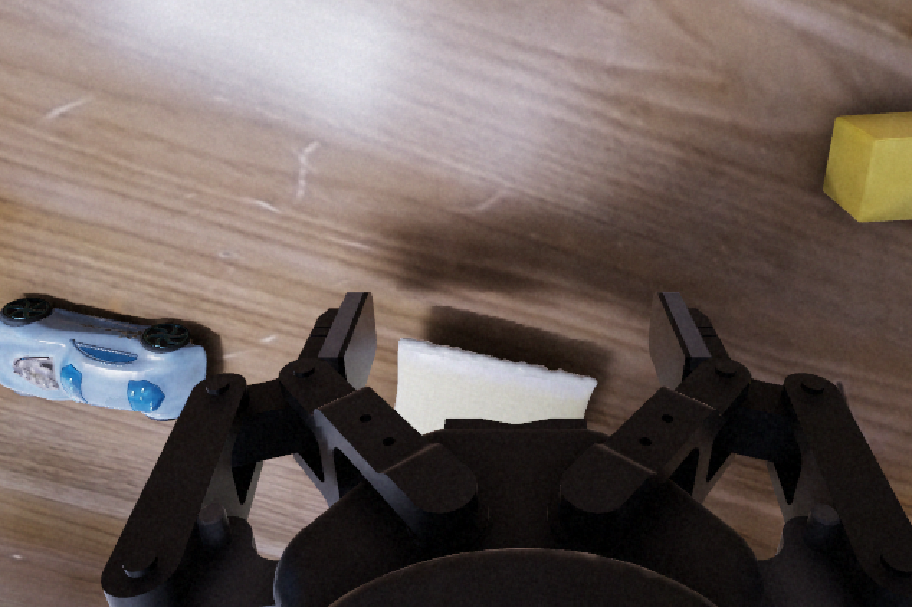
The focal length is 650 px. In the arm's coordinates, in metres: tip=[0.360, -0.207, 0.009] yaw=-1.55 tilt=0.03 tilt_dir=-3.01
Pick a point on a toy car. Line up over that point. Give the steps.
Toy car: pixel (91, 347)
Where the gripper would land: (511, 274)
Offset right in the picture ≈ -0.142 m
Offset up in the picture ≈ -0.020 m
Picture right, in the arm's axes = (cos(yaw), sin(yaw)) = (cos(-1.55), sin(-1.55)) = (0.021, -1.000)
Picture up, in the arm's axes = (-sin(yaw), cos(yaw)) = (1.000, 0.021)
Move = offset right × picture right + offset up × picture up = -0.142 × (0.021, -1.000) + (-0.020) × (1.000, 0.021) = (-0.023, 0.142) m
Target = tip + move = (0.360, -0.207) + (-0.023, 0.142) = (0.337, -0.065) m
Distance to move = √((-0.023)² + 0.142²) = 0.144 m
Lined up before moving (within 0.02 m)? 0.144 ≥ 0.02, so no
